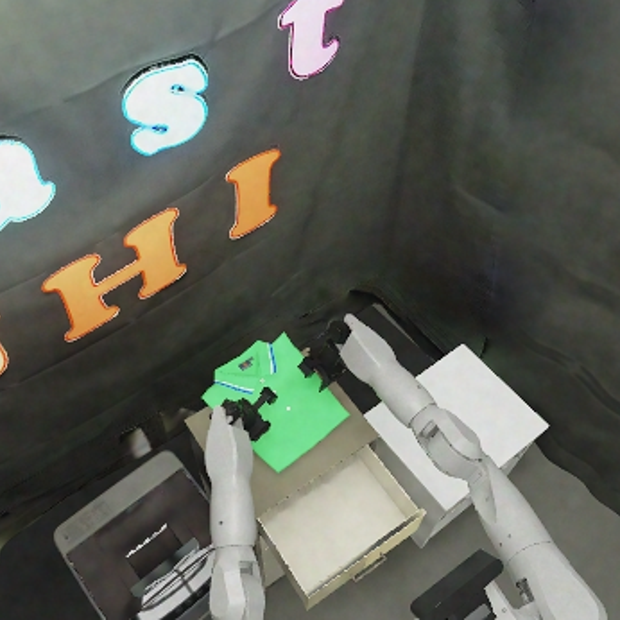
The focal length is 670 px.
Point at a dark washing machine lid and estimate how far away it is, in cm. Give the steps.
Position in the image: (117, 579)
Endpoints: (121, 514), (174, 584)
Span in the image = sqrt((174 - 121)^2 + (584 - 514)^2) = 88 px
Physical span: about 25.9 cm
Distance from the camera = focal length * physical span / span in the image = 670 * 25.9 / 88 = 197.2 cm
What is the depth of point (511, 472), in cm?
280.5
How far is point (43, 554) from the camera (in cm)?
264.8
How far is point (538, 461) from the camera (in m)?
2.829
